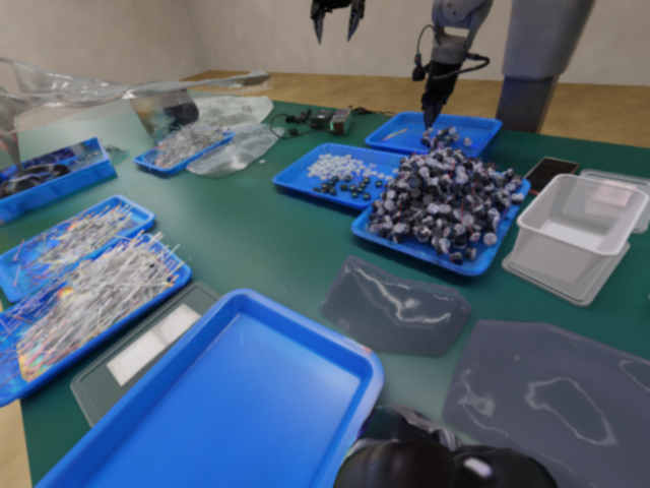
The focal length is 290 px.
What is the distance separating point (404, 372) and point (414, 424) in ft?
0.251

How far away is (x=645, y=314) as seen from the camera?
396 mm

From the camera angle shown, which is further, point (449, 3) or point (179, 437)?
point (449, 3)

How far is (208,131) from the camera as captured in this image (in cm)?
107.9

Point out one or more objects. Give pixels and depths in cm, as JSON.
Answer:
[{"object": "blue crate", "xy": [57, 191], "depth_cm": 96.6}, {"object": "shiny bag", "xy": [373, 309], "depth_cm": 44.7}, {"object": "blue tray", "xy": [298, 181], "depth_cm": 81.8}, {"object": "clear bag", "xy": [39, 109], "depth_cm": 94.3}, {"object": "translucent plastic tub", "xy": [582, 230], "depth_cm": 51.6}, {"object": "thin sticks", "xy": [92, 230], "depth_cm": 76.1}]

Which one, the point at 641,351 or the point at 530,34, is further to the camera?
the point at 530,34

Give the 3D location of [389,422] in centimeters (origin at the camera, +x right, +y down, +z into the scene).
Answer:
(7.2, 19.9, 32.0)

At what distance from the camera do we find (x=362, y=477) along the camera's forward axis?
21.4 cm

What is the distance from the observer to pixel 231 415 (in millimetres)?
384

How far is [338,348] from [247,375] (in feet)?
0.468

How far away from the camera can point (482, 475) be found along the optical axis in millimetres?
251

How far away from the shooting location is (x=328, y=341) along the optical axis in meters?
0.412

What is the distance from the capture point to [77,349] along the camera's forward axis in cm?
49.1

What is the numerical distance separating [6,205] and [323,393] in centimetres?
118.0

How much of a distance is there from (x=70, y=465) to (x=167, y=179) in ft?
2.732

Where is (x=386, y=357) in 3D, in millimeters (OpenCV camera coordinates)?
(88, 163, 411)

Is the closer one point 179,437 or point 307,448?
point 307,448

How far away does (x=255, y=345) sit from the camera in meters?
0.456
